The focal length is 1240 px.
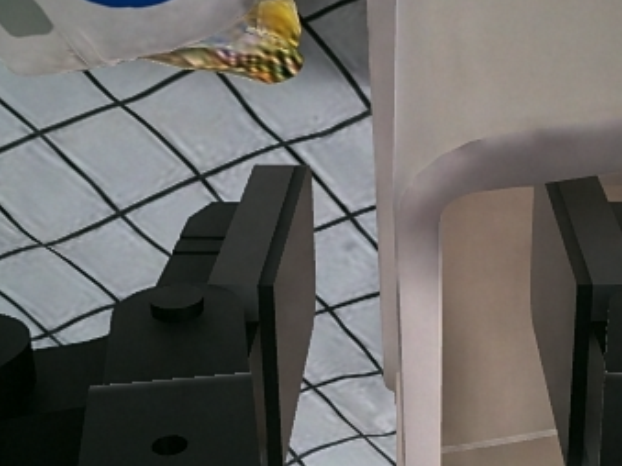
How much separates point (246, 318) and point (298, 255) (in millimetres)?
20

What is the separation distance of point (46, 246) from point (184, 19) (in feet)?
0.607

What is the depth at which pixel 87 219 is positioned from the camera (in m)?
0.499

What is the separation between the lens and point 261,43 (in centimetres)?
37.4

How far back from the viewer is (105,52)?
0.367m

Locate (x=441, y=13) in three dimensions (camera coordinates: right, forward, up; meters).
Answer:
(0.014, 0.134, 0.024)

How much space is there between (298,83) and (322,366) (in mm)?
177

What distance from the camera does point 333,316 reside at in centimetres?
54.6

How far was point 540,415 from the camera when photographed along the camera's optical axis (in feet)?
0.572

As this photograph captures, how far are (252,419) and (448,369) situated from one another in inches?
3.76

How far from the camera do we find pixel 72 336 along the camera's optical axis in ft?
1.840

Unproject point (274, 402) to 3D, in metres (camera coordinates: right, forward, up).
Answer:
(-0.004, 0.127, -0.017)

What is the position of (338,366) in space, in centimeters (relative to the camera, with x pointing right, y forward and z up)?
(1.3, 57.5, -6.1)

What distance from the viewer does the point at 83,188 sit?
48.9cm

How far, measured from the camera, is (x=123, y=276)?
1.736 feet

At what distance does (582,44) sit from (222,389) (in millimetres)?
59

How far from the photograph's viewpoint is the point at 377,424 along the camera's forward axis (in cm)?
60.5
